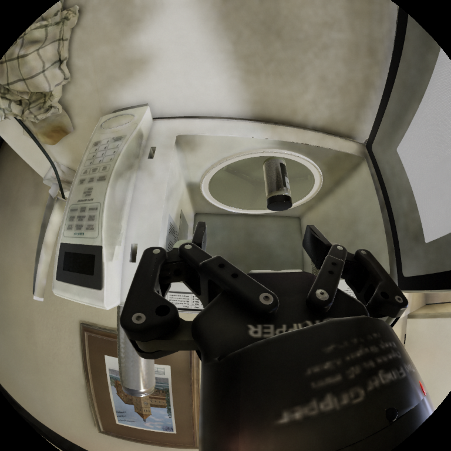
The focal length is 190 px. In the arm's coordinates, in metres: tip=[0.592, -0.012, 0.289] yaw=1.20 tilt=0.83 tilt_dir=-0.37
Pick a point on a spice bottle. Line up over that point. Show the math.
Spice bottle: pixel (273, 179)
Where the gripper would land: (245, 86)
Error right in the picture ≈ 0.057 m
Error up in the picture ≈ -0.111 m
Picture right, in the arm's axes = (cos(yaw), sin(yaw)) = (cos(1.20), sin(1.20)) = (0.362, 0.932)
Picture up, in the arm's axes = (-sin(yaw), cos(yaw)) = (-0.932, 0.362)
Move = error right * picture right + error up * picture up = 0.057 * (0.362, 0.932) + (-0.111) * (-0.932, 0.362) = (0.124, 0.013) m
New position = tip + move = (0.592, -0.012) + (0.124, 0.013) = (0.716, 0.001) m
Length of the move = sqrt(0.124^2 + 0.013^2) = 0.125 m
Lined up to begin with (within 0.02 m)? 0.125 >= 0.02, so no
